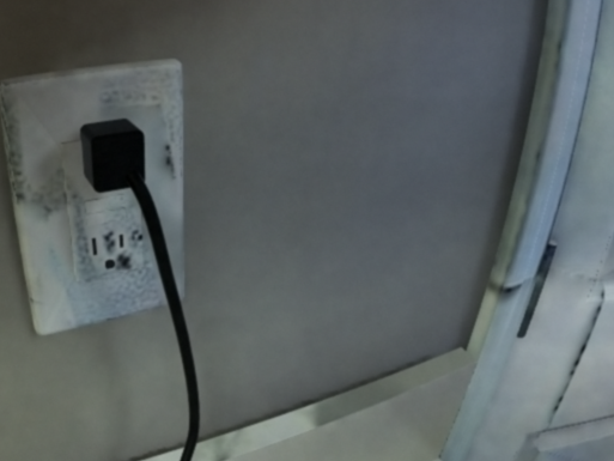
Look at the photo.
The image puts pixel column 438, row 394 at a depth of 16.4 in.
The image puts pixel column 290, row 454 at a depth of 13.7 in.
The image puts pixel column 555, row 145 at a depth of 15.4 in.
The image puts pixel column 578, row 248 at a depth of 19.1 in.
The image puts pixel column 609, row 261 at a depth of 20.5 in.
